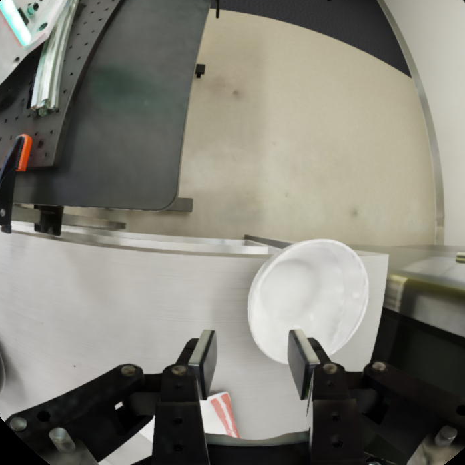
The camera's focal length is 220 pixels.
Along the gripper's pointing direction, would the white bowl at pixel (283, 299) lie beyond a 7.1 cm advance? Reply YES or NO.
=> YES.
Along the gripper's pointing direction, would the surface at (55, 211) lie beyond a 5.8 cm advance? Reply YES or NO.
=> YES.
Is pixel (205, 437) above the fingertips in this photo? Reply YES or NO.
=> NO.
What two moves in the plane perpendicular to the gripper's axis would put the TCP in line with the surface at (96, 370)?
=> To line the gripper up with the surface at (96, 370) in its own frame, it should move 20.8 cm left and 13.9 cm down.
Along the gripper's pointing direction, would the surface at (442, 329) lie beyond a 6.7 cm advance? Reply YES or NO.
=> YES.
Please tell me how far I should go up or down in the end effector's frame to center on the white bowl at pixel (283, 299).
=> The TCP, moving up or down in the gripper's frame to center on the white bowl at pixel (283, 299), needs to go 2.4 cm down.
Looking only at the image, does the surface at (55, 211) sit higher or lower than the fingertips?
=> The surface at (55, 211) is higher in the image.
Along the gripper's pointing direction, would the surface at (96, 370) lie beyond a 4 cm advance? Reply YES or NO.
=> YES.
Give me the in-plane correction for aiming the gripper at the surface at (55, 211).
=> For a straight-on approach to the surface at (55, 211), shift the end effector 26.7 cm left and 8.0 cm up.
